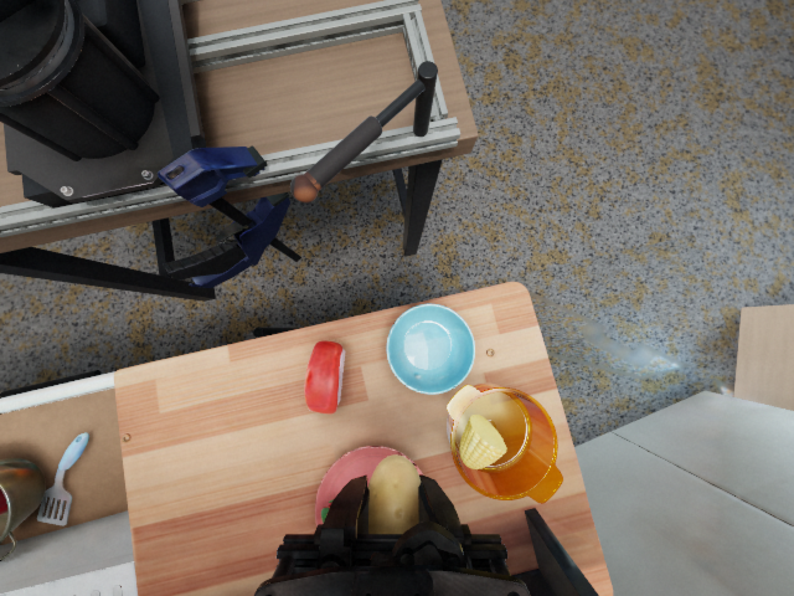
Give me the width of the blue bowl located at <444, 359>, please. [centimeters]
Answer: 7.3cm
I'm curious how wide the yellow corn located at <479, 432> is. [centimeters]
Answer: 3.7cm
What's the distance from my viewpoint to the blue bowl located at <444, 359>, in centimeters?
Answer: 24.5cm
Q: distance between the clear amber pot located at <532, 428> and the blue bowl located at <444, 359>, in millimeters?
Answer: 95mm
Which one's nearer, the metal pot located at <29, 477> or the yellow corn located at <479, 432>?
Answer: the yellow corn
